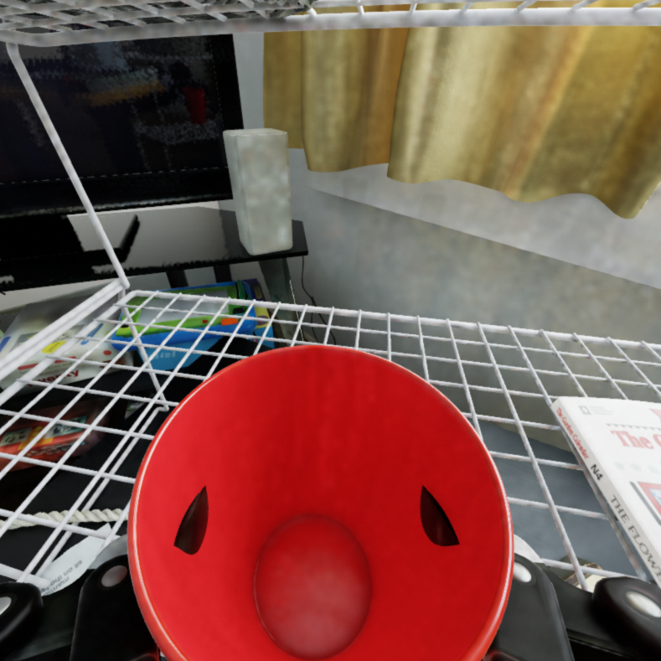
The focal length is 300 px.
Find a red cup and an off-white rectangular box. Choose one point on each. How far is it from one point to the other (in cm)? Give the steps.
Red cup: pixel (287, 432), depth ≈ 11.4 cm
Off-white rectangular box: pixel (268, 230), depth ≈ 61.1 cm
Gap across the image ≈ 28.4 cm
Depth gap = 61.1 - 11.4 = 49.7 cm
Total distance = √(gap across the image² + depth gap²) = √(28.4² + 49.7²) = 57.2 cm
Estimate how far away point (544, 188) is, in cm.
39.2
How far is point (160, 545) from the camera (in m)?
0.062
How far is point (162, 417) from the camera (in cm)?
43.1
